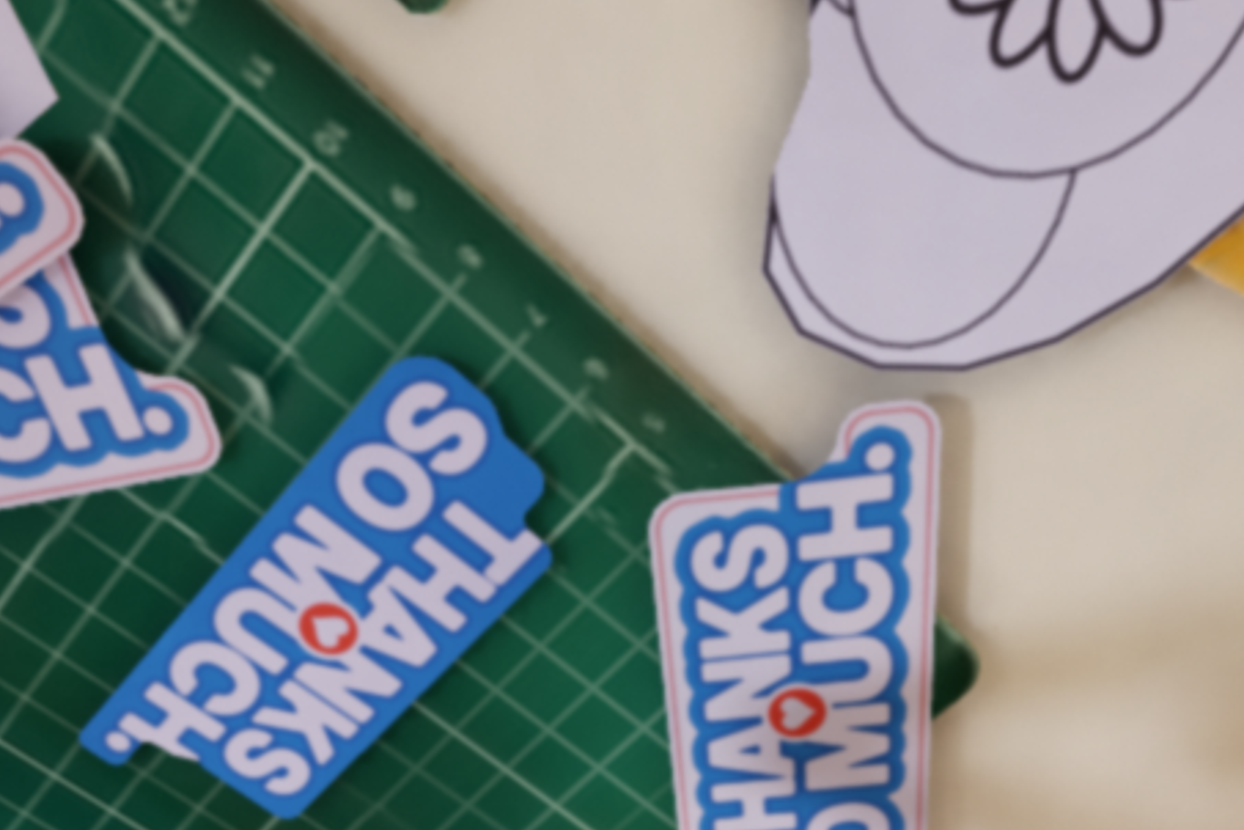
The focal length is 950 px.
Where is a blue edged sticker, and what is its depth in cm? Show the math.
Position in the image: (270, 660)
Edges: (247, 539), (424, 689)
Size in the image = √((424 - 247)² + (689 - 539)²) = 232 px
Physical size ≈ 3.2 cm
Distance from the camera = focal length × physical size / size in the image = 950 × 3.2 / 232 = 13.1 cm
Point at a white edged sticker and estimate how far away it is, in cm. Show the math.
Position in the image: (786, 630)
Edges: (661, 659), (933, 668)
Size in the image = √((933 - 661)² + (668 - 659)²) = 272 px
Physical size ≈ 3.8 cm
Distance from the camera = focal length × physical size / size in the image = 950 × 3.8 / 272 = 13.3 cm
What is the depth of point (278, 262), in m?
0.115
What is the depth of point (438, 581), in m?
0.131
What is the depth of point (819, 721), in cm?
13.8
